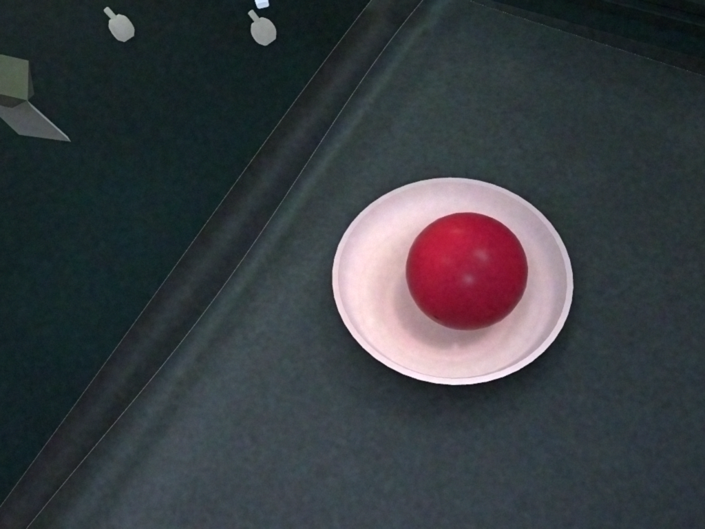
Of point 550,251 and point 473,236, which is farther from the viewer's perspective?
point 550,251

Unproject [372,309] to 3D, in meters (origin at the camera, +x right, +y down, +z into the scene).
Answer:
(0.009, 0.021, 0.302)

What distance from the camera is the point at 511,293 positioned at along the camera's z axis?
0.267m

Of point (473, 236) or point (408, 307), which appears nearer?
point (473, 236)

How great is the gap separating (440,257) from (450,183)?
0.055 meters

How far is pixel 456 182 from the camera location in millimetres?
306

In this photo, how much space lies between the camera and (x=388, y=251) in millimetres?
315

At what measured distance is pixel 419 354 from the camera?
29.3 cm

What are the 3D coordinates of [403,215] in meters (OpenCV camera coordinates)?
(0.024, -0.023, 0.313)

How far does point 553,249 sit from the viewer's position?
0.289 meters

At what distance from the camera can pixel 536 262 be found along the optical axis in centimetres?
29.9

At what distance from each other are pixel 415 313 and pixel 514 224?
6.1 cm

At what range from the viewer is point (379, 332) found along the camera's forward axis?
0.295 metres

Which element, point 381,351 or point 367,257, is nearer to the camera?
point 381,351

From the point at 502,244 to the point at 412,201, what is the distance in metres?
0.059

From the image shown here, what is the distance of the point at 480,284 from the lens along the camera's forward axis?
26.1 cm
